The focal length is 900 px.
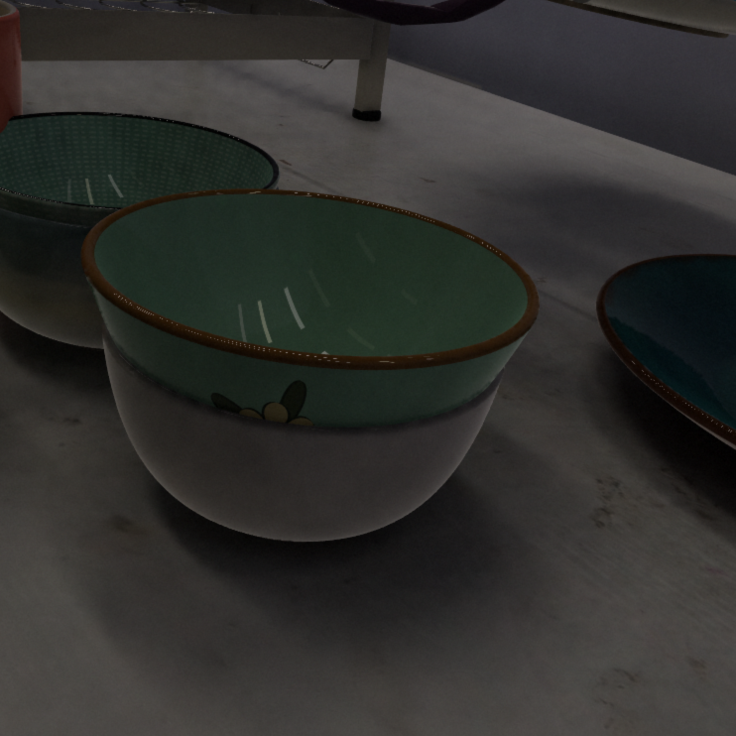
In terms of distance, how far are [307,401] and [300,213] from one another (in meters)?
0.112

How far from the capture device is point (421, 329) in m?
0.279

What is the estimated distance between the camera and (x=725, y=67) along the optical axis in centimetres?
75.1

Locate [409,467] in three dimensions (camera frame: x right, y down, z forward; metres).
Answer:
(0.010, 0.024, 0.218)

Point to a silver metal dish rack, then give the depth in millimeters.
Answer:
(236,36), 598 millimeters

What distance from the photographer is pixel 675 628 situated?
24.1 cm

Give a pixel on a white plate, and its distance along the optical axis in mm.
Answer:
[683, 8], 422 mm

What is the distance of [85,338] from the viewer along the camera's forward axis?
30.0cm

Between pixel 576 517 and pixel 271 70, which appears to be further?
pixel 271 70

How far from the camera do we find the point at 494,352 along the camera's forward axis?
0.208 m

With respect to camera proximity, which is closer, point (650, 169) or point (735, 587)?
point (735, 587)

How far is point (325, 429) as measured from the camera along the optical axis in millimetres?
203

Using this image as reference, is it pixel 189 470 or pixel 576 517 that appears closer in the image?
pixel 189 470

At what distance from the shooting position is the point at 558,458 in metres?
0.307

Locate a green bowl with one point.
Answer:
(300, 273)

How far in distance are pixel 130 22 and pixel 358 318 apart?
353mm

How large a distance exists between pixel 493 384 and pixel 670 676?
0.084 meters

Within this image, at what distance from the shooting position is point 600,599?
0.810ft

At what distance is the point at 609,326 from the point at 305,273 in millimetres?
117

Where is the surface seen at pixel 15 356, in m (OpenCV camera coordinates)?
(-0.125, -0.004, 0.317)
